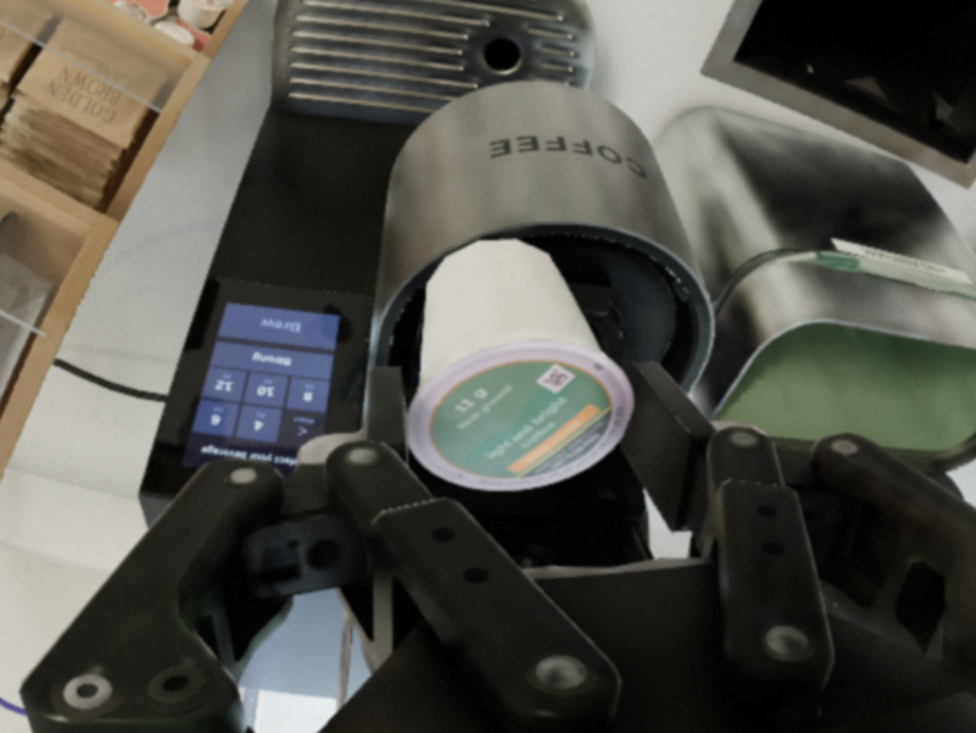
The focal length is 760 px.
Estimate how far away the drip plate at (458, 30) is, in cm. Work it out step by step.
Actual size ≈ 19.6 cm
Opposite edges: (273, 19), (597, 55)
Apparent size = sqrt((597 - 273)^2 + (55 - 19)^2) = 326 px
Depth = focal length * actual size / apparent size = 760 * 19.6 / 326 = 45.7 cm
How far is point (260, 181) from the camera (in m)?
0.415
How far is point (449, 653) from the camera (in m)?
0.078
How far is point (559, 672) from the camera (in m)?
0.067
